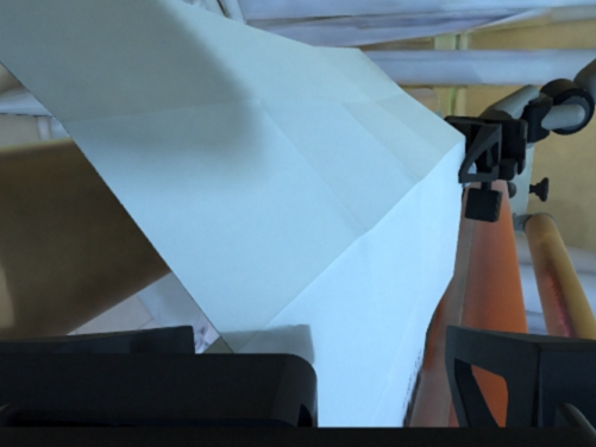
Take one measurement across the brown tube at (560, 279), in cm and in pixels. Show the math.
Physical size ≈ 9.2 cm
Edge pixels: (537, 289), (576, 273)
Size in the image = sqrt((576 - 537)^2 + (289 - 273)^2) = 42 px
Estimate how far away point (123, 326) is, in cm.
135.1
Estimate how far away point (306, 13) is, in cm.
165.6
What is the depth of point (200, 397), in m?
0.086
